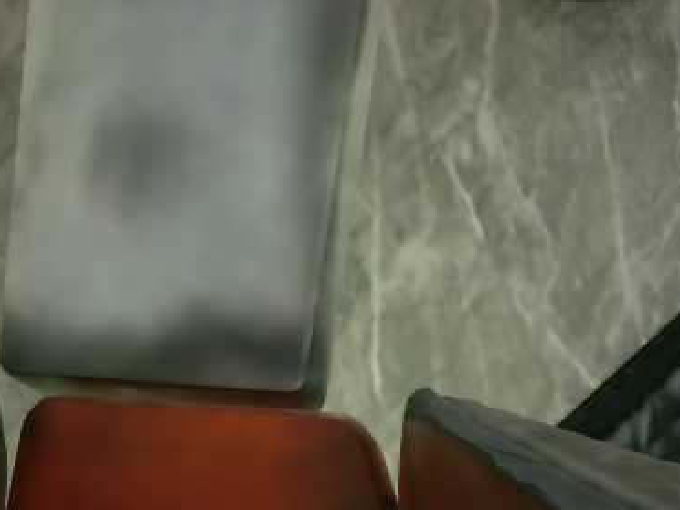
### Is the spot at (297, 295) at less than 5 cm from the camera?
No

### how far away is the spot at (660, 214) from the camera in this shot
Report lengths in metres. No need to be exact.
0.33 m

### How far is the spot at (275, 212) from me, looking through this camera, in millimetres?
114 mm

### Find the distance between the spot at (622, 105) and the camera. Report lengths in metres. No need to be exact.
0.32 m

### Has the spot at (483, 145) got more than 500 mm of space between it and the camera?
No

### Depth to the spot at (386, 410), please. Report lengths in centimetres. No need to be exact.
28 cm

